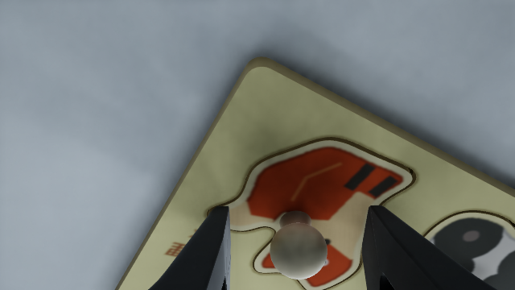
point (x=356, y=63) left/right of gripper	right
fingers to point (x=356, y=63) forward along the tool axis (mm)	9
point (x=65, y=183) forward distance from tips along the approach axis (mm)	9
